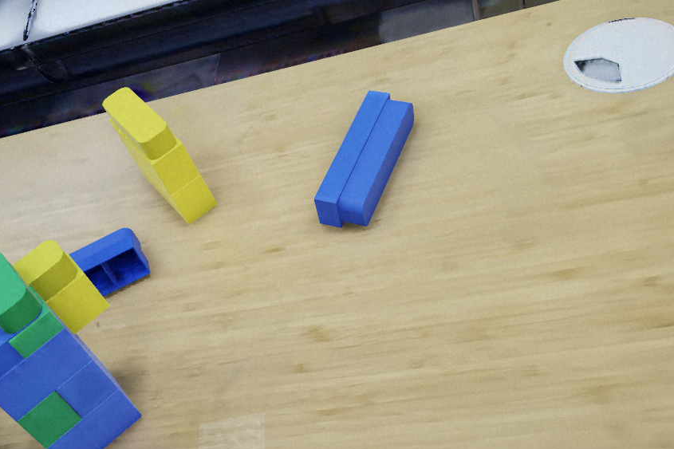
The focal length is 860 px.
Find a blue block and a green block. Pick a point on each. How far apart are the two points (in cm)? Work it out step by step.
Blue block: at (86, 391), depth ≈ 58.6 cm
Green block: at (57, 423), depth ≈ 58.4 cm
Gap in the image plane ≈ 2.9 cm
Depth gap = 58.6 − 58.4 = 0.2 cm
Distance = √(gap in the image plane² + depth gap²) = √(2.9² + 0.2²) = 2.9 cm
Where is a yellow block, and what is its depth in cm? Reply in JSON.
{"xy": [137, 119], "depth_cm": 71.5}
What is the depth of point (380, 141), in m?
0.693
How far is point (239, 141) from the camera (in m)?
0.805
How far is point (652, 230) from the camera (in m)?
0.580
